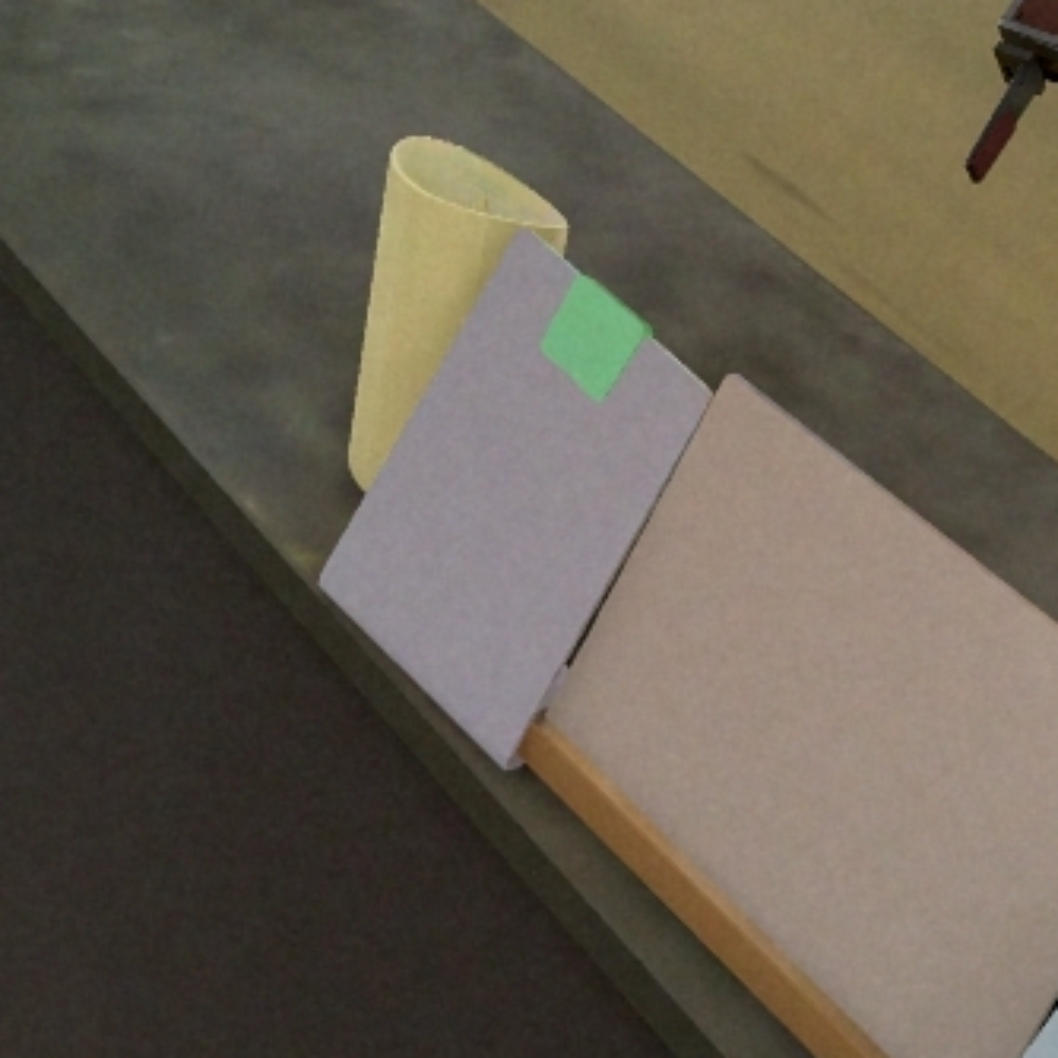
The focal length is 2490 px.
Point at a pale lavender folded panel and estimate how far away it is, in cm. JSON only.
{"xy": [467, 590], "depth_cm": 90.6}
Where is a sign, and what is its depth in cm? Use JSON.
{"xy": [803, 717], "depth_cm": 81.9}
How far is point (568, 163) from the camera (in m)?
1.27
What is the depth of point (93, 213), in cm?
114.8
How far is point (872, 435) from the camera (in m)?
1.11
